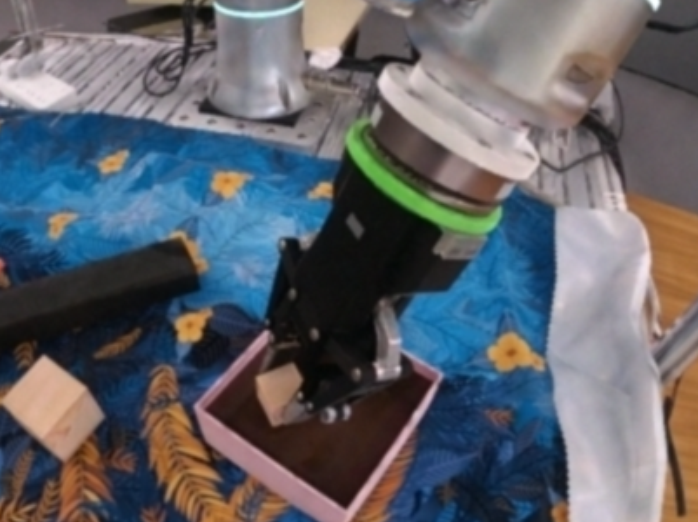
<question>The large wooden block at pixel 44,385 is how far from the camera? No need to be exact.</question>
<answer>roughly 41 cm</answer>
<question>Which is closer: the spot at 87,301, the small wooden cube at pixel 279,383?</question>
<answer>the small wooden cube at pixel 279,383</answer>
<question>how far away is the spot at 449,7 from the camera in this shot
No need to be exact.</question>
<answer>roughly 21 cm</answer>
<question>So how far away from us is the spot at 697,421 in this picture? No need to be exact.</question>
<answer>roughly 134 cm</answer>
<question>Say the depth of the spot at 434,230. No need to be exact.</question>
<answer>roughly 26 cm</answer>
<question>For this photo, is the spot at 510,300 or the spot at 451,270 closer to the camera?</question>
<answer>the spot at 451,270</answer>
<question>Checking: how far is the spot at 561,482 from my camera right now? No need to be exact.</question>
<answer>roughly 46 cm</answer>
